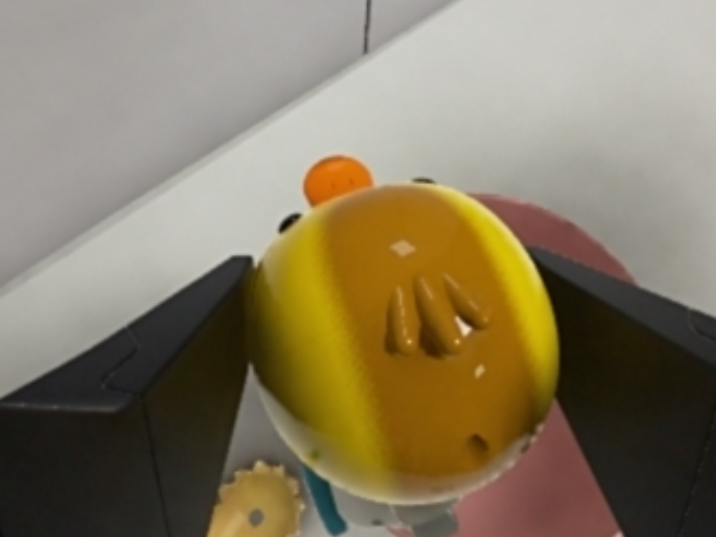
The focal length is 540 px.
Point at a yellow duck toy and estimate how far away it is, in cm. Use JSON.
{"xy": [354, 330], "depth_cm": 6.9}
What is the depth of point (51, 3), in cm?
20.6
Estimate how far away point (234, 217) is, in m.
0.33
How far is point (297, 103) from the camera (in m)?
0.37
